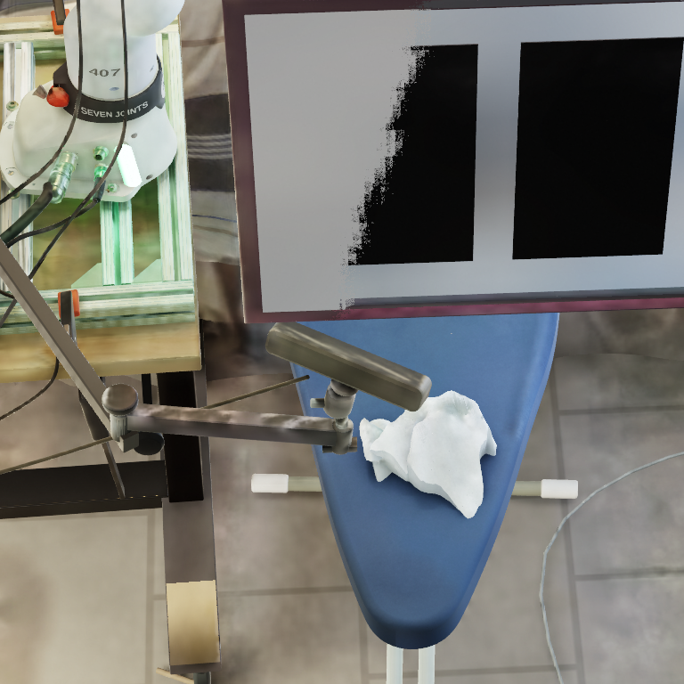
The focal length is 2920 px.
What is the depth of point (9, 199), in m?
3.668
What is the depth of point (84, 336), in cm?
357.8
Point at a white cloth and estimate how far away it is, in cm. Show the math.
Position in the image: (445, 425)
Edges: (412, 484), (450, 390)
Span in the image = √((450 − 412)² + (484 − 390)²) = 101 px
True span ≈ 11.5 cm
Distance = focal length × true span ÷ span in the image = 2920 × 11.5 ÷ 101 = 332.5 cm
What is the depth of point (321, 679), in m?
4.195
